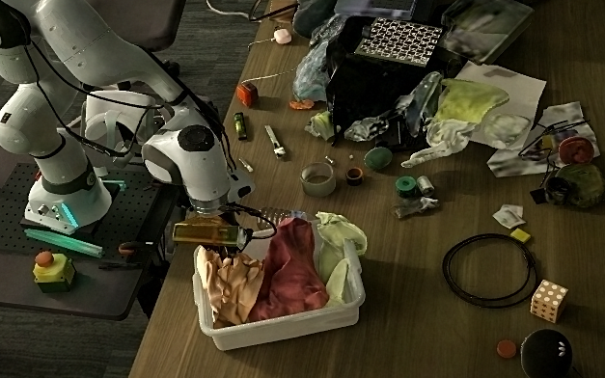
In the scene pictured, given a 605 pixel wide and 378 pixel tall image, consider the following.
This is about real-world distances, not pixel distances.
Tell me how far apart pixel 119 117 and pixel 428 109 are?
804mm

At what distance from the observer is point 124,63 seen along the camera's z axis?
5.189 feet

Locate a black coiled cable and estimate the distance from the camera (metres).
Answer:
(529, 265), 1.896 metres

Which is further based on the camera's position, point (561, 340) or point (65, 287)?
point (65, 287)

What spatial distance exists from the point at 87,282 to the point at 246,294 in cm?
43.4

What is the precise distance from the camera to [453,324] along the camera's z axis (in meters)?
1.827

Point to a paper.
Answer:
(510, 160)

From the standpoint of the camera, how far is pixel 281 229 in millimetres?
1908

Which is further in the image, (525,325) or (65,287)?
(65,287)

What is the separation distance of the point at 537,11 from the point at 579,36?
17.1 centimetres

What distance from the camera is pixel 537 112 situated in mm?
2268

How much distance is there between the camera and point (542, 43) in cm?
247.0

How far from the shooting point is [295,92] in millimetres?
2398

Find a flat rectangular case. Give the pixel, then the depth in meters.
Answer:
[504,18], 2.439 meters

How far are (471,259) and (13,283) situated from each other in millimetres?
1099

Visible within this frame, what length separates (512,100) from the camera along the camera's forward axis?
2.268m

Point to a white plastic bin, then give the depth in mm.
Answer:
(268, 332), 1808 mm

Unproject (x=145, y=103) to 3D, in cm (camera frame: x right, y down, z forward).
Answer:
(-39.5, -21.4, 211.5)

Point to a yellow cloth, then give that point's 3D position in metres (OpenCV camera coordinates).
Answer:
(463, 99), at (0.420, -0.233, 2.215)

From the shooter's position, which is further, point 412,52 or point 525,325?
point 412,52

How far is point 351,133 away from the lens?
7.285ft

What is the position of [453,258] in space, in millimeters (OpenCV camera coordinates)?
(350, 162, 1953)
